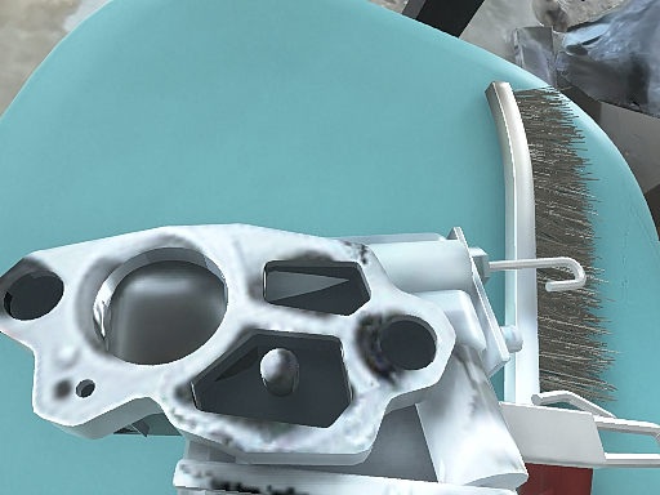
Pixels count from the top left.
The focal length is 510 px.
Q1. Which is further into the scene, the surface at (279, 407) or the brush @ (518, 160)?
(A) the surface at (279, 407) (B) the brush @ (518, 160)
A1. B

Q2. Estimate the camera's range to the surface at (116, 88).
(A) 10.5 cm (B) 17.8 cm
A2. B

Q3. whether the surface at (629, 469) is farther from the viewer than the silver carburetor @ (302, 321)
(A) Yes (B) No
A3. A

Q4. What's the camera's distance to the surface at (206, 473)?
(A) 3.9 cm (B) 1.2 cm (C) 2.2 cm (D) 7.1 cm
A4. D

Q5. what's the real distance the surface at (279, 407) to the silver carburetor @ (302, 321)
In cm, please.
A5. 1.4 cm

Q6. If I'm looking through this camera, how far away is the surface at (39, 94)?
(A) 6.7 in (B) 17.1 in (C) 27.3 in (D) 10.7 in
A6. A

